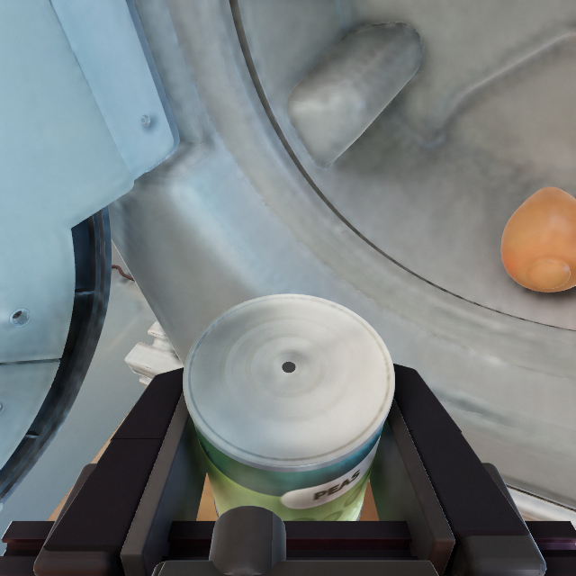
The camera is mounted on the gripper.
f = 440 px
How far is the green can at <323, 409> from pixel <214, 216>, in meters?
0.094 m
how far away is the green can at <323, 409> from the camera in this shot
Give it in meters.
0.085 m
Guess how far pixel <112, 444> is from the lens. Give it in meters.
0.083 m
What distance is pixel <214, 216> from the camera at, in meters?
0.158 m
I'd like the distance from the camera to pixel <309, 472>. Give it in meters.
0.079 m
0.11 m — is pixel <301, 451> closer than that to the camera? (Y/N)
Y
